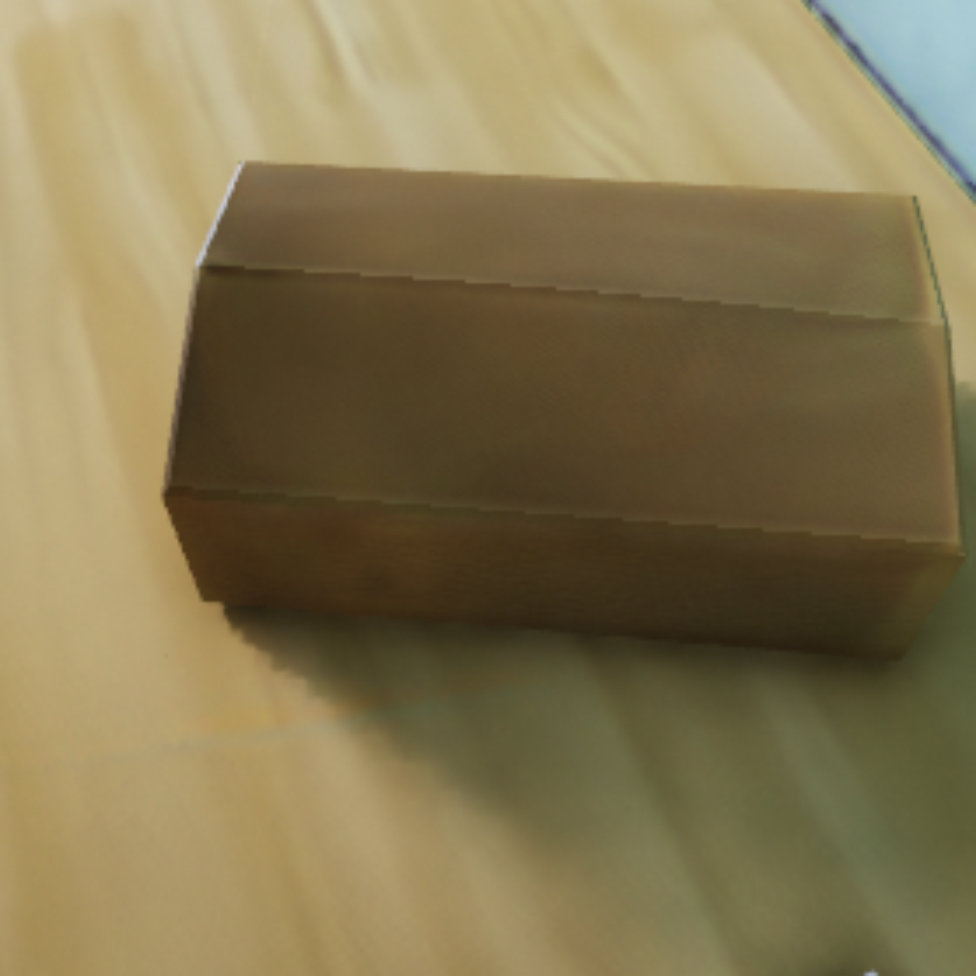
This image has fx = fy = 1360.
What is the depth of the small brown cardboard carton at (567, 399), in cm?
25.7
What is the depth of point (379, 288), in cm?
26.8
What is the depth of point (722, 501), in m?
0.249
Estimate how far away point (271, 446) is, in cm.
26.0
